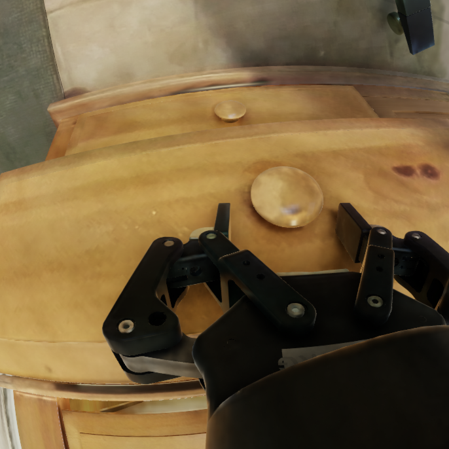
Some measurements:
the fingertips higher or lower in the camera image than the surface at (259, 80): lower
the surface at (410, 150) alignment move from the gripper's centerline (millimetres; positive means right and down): (132, -32)
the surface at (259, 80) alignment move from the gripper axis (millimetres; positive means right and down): (10, -104)
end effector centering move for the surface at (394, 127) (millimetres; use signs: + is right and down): (130, -49)
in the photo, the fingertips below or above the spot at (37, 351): above
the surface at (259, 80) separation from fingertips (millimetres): 438
